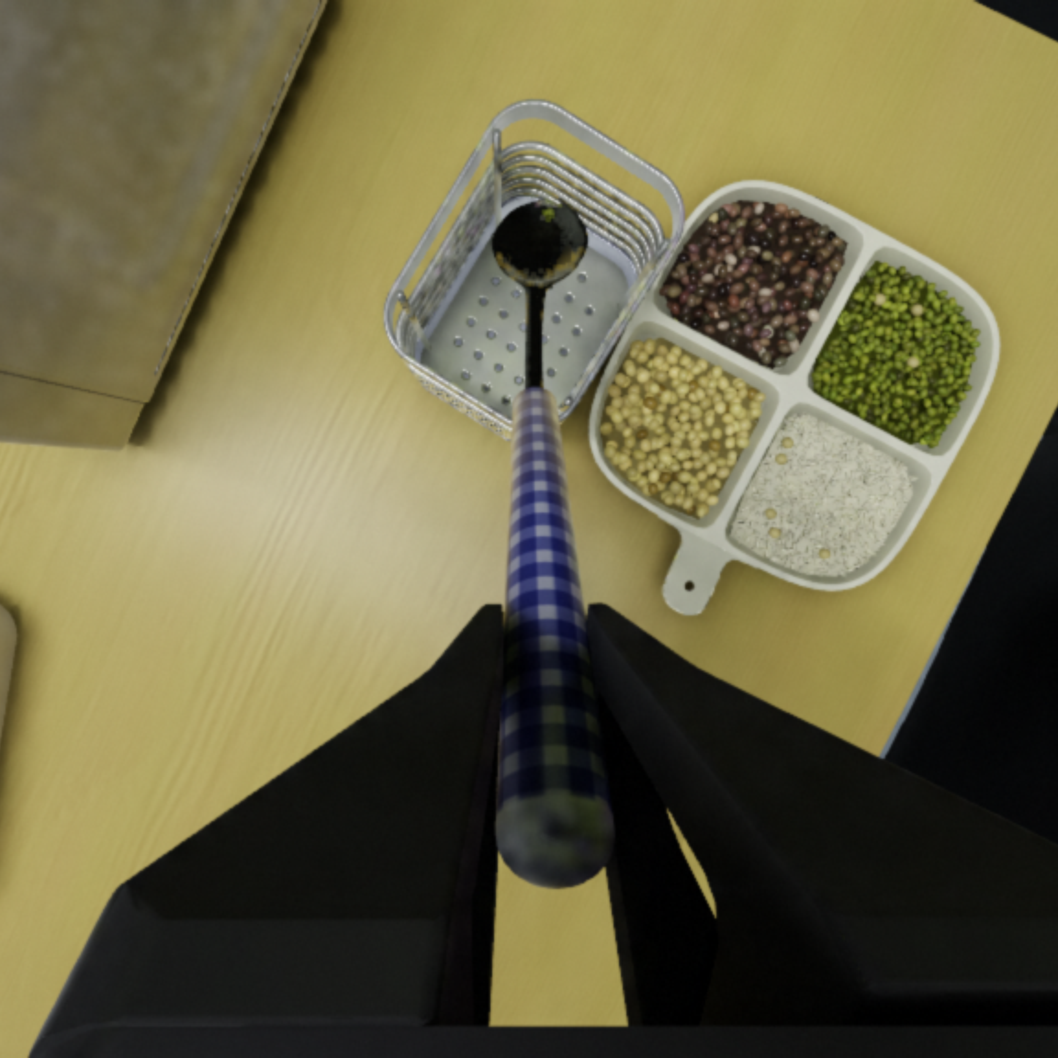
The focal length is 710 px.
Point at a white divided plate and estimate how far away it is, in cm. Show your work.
Location: (700, 546)
Edges: (671, 607), (879, 231)
Apparent span = √((879 − 671)² + (607 − 231)²) = 430 px
Actual span ≈ 19.7 cm
Distance = focal length × actual span / apparent span = 710 × 19.7 / 430 = 32.5 cm
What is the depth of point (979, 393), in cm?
32.9
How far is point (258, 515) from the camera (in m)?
0.353
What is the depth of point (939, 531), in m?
0.353
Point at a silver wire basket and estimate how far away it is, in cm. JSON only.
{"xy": [585, 322], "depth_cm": 33.5}
